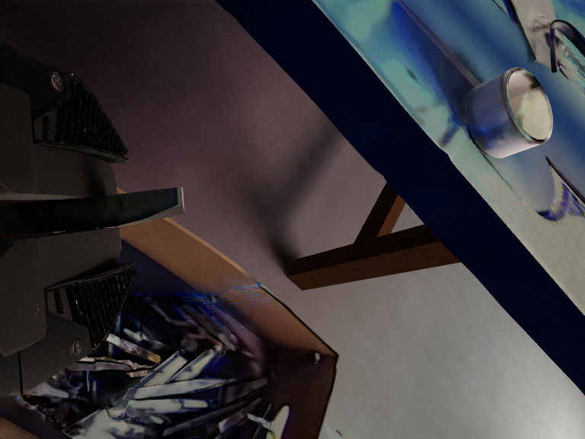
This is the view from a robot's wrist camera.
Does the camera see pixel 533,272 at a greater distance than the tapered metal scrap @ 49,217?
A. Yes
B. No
A. Yes
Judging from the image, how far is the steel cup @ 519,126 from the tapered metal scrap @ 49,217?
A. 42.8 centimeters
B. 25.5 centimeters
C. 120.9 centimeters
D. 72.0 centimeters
B. 25.5 centimeters
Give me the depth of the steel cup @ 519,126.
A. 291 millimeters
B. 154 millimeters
A. 291 millimeters
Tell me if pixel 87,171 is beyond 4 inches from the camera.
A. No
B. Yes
B. Yes
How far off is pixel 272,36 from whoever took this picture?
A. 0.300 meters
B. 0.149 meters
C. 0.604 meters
A. 0.300 meters
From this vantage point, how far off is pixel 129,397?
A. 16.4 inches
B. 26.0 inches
B. 26.0 inches
